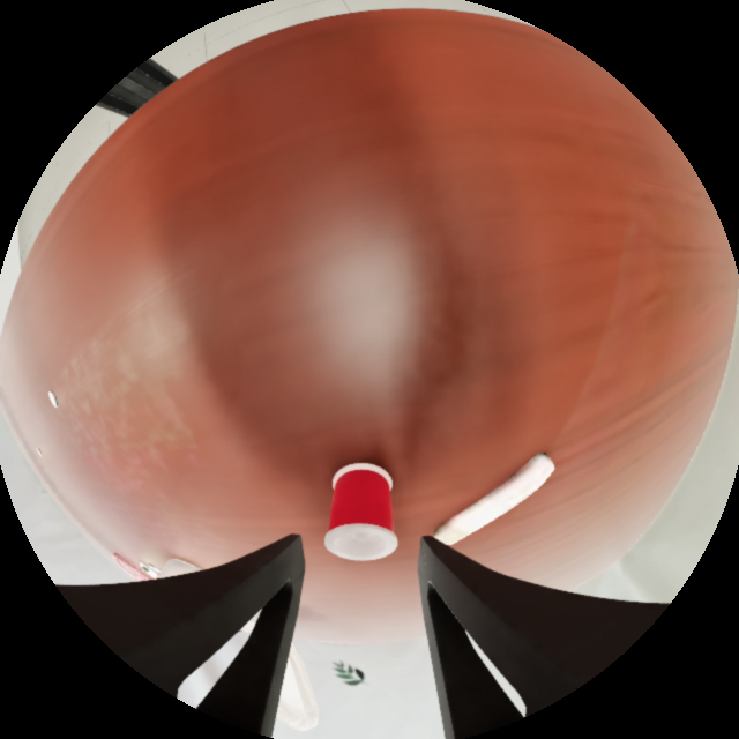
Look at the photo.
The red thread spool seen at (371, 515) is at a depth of 7 cm.
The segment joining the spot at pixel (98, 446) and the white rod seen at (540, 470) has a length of 24 cm.
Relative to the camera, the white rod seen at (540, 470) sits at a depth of 9 cm.
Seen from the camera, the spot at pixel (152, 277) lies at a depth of 6 cm.
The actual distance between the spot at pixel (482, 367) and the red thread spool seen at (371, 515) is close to 6 cm.
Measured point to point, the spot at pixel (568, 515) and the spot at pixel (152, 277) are 24 cm apart.
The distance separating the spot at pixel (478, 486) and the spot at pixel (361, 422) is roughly 6 cm.
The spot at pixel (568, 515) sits 12 cm from the camera.
